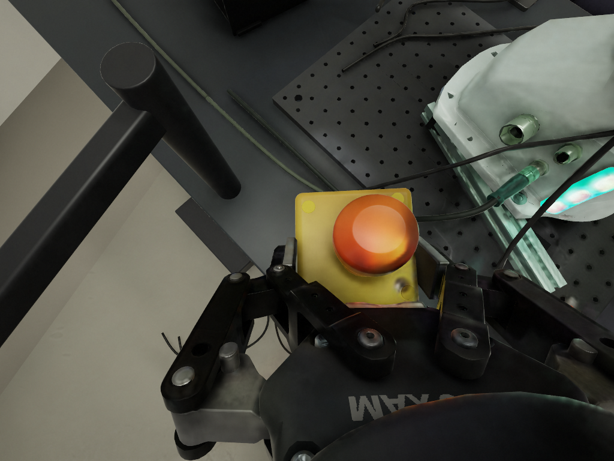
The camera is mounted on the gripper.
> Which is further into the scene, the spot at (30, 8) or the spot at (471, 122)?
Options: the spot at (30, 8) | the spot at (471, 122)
the spot at (30, 8)
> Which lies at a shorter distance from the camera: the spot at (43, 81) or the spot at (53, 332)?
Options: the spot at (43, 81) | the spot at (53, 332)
the spot at (53, 332)
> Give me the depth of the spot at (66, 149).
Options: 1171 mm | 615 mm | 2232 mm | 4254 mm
1171 mm
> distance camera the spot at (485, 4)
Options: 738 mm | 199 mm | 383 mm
383 mm
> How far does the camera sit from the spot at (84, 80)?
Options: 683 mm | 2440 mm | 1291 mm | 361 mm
361 mm
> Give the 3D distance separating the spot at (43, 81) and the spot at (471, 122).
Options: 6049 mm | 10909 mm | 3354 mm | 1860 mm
1860 mm
